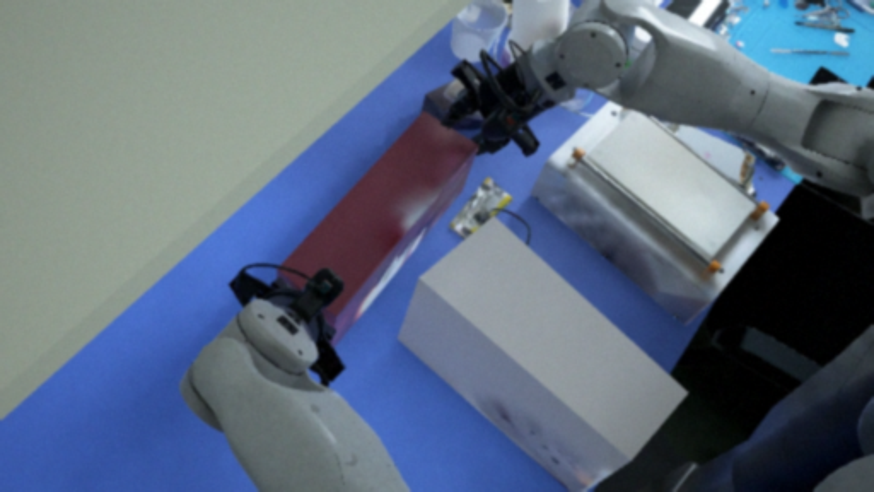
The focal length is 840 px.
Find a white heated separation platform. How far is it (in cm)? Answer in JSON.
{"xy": [620, 190], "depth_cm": 111.0}
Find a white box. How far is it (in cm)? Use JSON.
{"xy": [509, 328], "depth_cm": 91.3}
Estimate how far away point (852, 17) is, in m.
1.52
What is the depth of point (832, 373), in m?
0.77
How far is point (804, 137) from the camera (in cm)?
97.0
